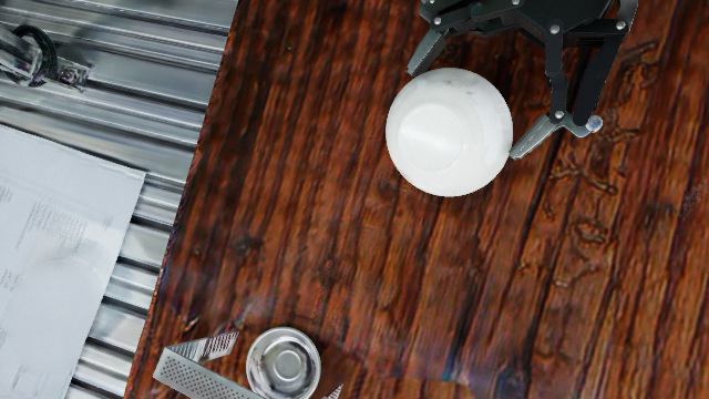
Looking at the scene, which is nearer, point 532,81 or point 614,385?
point 614,385

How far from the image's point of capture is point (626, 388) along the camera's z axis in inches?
15.09

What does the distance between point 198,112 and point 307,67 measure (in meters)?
0.120

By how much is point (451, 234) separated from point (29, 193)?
0.418 meters

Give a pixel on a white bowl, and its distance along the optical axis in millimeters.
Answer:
[443, 154], 364 millimeters

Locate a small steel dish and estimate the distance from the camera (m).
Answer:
[270, 359], 0.438 m

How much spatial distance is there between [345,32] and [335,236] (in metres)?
0.190

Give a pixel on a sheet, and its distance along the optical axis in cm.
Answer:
(141, 175), 48.8 cm

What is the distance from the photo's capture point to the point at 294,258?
449 millimetres

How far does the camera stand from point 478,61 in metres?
0.445

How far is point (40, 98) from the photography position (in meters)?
0.530

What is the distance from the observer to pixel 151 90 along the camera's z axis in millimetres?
506

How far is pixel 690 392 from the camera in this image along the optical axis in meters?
0.375

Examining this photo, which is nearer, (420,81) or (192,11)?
(420,81)

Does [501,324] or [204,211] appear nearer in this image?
[501,324]

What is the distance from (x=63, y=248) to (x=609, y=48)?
499 mm

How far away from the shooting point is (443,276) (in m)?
0.422

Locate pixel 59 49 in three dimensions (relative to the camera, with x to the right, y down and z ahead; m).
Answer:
(-0.311, -0.158, 0.535)

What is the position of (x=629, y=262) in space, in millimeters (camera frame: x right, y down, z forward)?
(215, 49, 396)

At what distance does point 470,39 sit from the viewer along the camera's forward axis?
1.475 ft
